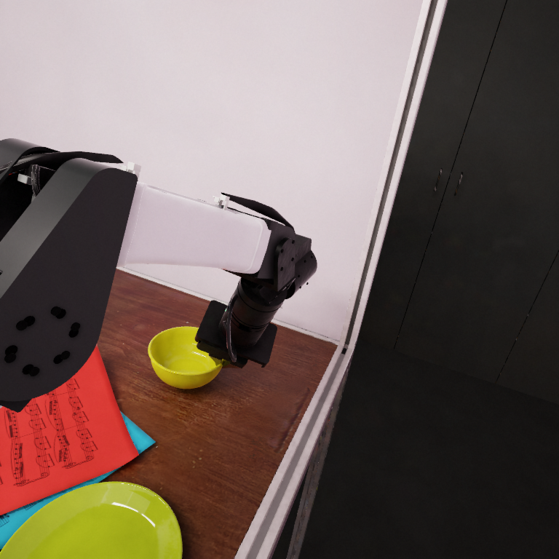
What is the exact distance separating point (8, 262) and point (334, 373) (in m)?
0.555

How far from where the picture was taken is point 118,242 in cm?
20.7

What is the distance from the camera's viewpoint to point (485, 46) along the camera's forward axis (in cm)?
155.5

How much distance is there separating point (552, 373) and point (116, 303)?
205.8cm

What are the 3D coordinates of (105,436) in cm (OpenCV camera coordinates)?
(-21.3, 19.2, 46.9)

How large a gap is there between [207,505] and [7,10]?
1.001 m

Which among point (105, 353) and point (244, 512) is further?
point (105, 353)

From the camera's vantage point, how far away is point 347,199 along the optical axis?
2.131ft

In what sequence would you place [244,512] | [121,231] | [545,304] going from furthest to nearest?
[545,304] > [244,512] > [121,231]

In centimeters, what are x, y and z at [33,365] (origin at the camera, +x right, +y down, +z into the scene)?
(-12.1, 4.2, 18.8)

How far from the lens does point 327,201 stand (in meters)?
0.664

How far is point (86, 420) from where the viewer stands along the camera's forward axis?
48.3 centimetres

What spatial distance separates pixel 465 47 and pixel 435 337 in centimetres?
135.0

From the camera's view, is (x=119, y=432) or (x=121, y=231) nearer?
(x=121, y=231)

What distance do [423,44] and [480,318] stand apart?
1696 millimetres

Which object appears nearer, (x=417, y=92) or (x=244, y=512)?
(x=244, y=512)

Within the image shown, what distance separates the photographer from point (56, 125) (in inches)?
33.00

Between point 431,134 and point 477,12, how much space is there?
46.7cm

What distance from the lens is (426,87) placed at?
1676 millimetres

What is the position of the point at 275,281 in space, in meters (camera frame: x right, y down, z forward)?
(-0.004, 0.002, 0.406)

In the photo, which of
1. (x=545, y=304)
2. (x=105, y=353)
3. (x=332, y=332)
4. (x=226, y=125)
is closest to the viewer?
(x=105, y=353)

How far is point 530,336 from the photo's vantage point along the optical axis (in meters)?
1.868

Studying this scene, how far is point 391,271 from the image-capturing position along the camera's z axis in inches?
79.19
